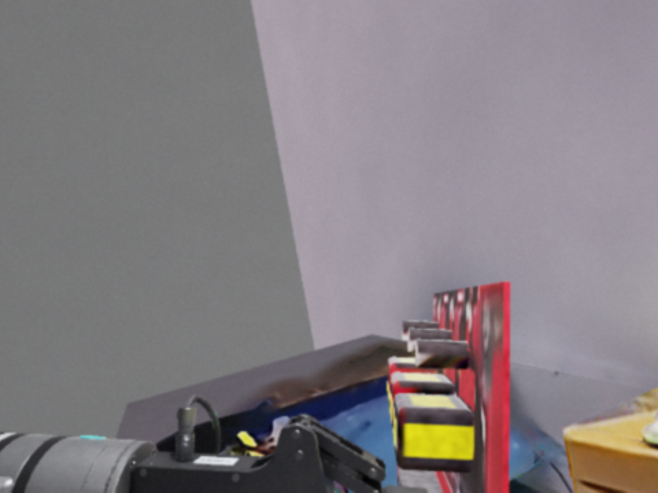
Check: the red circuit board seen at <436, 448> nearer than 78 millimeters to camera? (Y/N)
N

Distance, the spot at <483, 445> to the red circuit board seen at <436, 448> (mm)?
22

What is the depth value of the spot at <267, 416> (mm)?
1045

